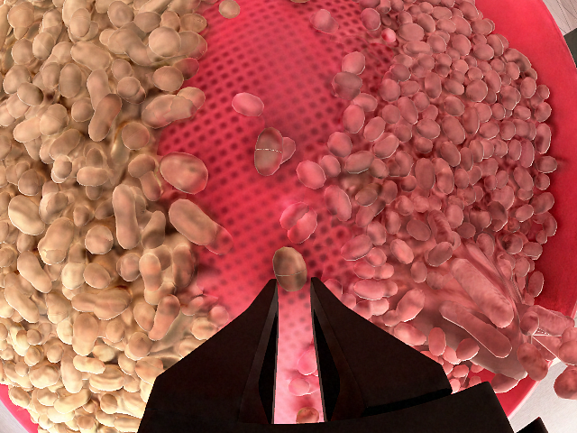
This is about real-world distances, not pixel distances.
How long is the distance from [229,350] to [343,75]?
11.0cm

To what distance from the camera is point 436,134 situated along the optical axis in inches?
3.87

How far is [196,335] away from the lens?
0.11 meters

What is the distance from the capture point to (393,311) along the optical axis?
10.6cm

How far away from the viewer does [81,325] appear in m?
0.08

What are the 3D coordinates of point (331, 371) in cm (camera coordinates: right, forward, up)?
(1.6, 8.3, -5.9)

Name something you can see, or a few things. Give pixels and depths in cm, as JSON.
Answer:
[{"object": "tan peanut", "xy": [286, 262], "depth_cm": 10.0}]

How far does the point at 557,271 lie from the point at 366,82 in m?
0.15

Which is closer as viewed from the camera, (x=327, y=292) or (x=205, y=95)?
(x=327, y=292)

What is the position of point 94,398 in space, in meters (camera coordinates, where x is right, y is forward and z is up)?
(-0.123, 0.096, -0.115)

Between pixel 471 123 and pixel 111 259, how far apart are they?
0.18 m

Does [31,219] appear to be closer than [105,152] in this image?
Yes

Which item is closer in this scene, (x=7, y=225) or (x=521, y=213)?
(x=7, y=225)

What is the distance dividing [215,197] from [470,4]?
179 mm

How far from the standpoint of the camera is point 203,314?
0.11m

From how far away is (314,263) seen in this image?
116 mm

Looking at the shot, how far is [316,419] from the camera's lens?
0.372 ft

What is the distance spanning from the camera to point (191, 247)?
0.11m
